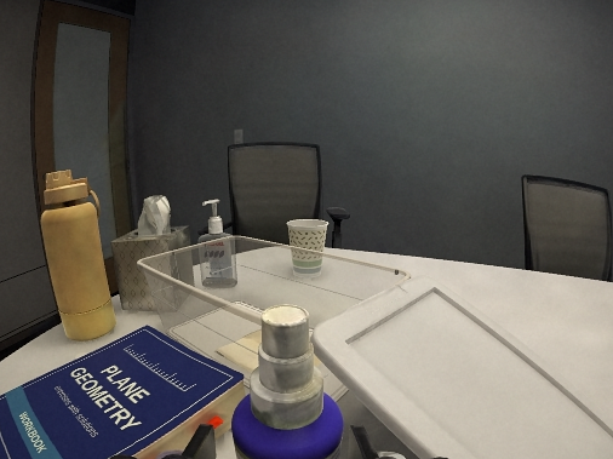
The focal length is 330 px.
- How far in the gripper's pointing direction does point 332,348 lie beyond the fingertips? Report lengths in m. Just the number.
= 0.061
- What's the forward offset of the yellow bottle @ 69,253 from the fingertips along the tool axis? Report lengths in m. Just the number.
= 0.231
- how far ahead of the gripper tips is point 510,426 along its axis
Report lengths in m. Just the number.
= 0.032
- The yellow bottle @ 69,253 is to the right of the end effector, true?
= no
